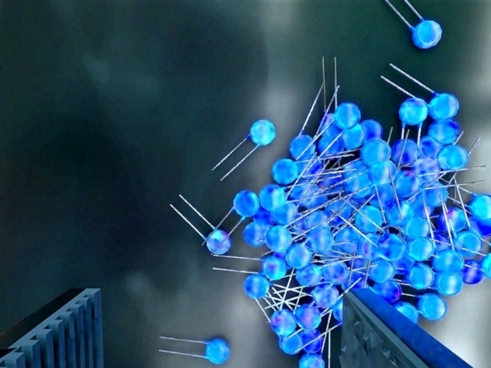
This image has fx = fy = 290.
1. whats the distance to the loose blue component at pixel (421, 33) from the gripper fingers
~161 mm.
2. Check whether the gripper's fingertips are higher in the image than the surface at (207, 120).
No.
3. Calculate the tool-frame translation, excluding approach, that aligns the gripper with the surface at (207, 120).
Left 10 mm and up 73 mm.
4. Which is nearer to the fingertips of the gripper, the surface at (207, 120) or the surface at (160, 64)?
The surface at (207, 120).
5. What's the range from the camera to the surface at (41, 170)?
~164 mm.
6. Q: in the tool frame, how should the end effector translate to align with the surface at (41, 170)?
Left 103 mm and up 47 mm.
